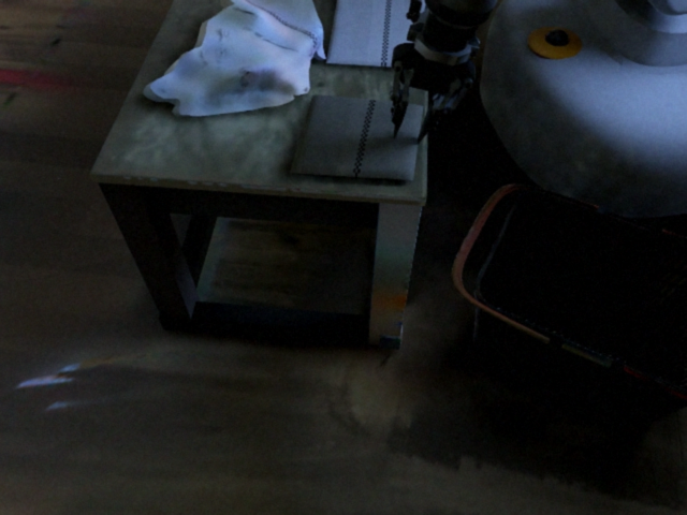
Operator: Estimate the distance that separates the folded towel near x=341, y=133 and pixel x=385, y=158. Give it in metres.
Robot: 0.069 meters.
Operator: how far away is the crumpled white towel near x=229, y=49 from the camera in this shot
Give it in metres.
Robot: 0.779 meters.
Operator: 0.3 meters — is the folded towel near x=341, y=133 closer than that to the camera? True or false?
Robot: False.
Operator: If you measured straight from the dark basket near x=585, y=340 to the crumpled white towel near x=229, y=49 with a ruler, what would you get (metres)?
Robot: 0.732 meters.
Operator: Has pixel x=563, y=384 got more than 0.6 meters of space between it and the camera? True or false?
Robot: True.
